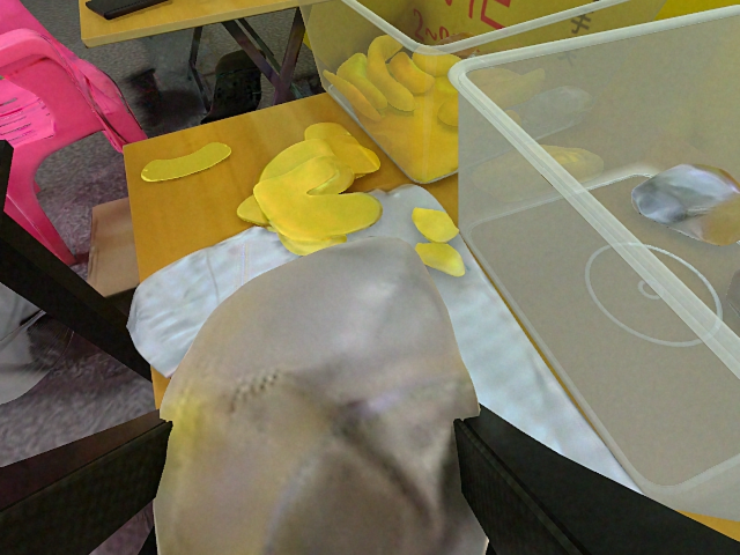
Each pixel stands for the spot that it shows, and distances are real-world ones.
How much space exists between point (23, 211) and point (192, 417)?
3.664ft

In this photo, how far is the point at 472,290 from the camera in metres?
0.306

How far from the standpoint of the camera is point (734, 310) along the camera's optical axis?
28.2 cm

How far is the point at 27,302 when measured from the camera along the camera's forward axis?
2.349 feet

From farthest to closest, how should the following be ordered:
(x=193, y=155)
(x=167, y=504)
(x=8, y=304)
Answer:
(x=8, y=304), (x=193, y=155), (x=167, y=504)

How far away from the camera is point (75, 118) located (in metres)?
0.792

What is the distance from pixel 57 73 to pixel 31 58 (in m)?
0.044

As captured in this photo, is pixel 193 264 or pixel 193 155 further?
pixel 193 155

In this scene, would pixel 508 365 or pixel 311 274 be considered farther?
pixel 508 365

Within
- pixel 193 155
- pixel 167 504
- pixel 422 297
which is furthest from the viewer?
pixel 193 155

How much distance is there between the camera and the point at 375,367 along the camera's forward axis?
0.058 metres

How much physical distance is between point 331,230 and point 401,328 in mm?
279

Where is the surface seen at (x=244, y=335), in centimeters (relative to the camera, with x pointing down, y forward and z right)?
(1.0, 6.3, -2.2)

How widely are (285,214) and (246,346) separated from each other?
296 mm

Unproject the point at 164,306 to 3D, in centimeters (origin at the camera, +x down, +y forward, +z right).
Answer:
(2.5, 30.6, -17.3)

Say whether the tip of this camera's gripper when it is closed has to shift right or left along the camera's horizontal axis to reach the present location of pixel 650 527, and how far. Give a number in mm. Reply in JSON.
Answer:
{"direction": "right", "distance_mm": 30}

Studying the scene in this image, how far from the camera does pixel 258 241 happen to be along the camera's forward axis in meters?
0.340

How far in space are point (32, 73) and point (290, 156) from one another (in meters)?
0.688

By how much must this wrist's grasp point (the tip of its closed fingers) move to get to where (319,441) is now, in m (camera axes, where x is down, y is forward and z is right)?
(-0.006, -0.026, 0.001)

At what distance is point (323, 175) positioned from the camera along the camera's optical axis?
371mm

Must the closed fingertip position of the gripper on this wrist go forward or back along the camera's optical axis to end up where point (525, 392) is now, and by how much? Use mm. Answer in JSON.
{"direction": "forward", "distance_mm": 180}

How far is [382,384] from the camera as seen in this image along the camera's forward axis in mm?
57

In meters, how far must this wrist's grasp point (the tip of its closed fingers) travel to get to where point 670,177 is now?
0.403

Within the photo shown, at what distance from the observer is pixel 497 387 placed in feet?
0.853

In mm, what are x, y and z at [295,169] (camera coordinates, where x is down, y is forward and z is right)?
(-113, 380, -78)

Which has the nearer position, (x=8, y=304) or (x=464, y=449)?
(x=464, y=449)

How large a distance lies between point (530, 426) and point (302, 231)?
236 millimetres
